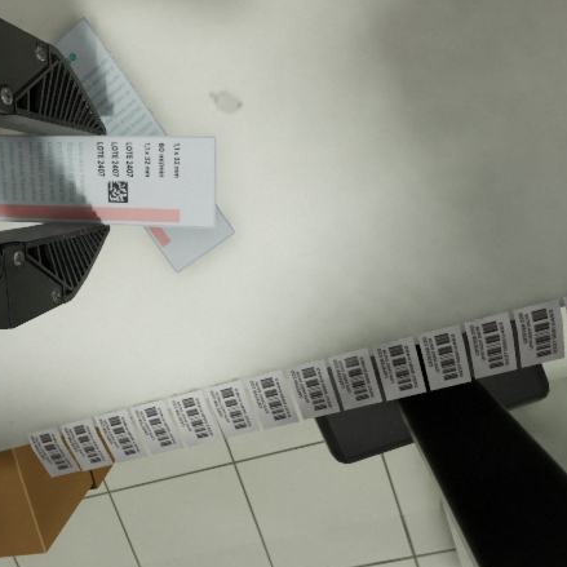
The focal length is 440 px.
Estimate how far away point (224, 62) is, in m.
0.21
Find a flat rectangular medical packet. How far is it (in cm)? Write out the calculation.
Location: (80, 172)
Edges: (74, 223), (75, 135)
Apparent size = sqrt((75 - 74)**2 + (223 - 135)**2) = 88 px
Actual size ~ 3.6 cm
Distance from the camera = focal length * actual size / apparent size = 440 * 3.6 / 88 = 18.0 cm
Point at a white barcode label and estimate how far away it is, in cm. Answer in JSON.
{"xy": [53, 446], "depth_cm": 26.0}
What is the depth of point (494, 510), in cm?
53.7
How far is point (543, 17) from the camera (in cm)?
19.1
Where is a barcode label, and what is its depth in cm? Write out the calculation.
Location: (452, 362)
Edges: (425, 362), (466, 352)
Apparent size = sqrt((466 - 425)**2 + (362 - 352)**2) = 42 px
Actual size ~ 2.0 cm
Distance from the camera = focal length * actual size / apparent size = 440 * 2.0 / 42 = 21.0 cm
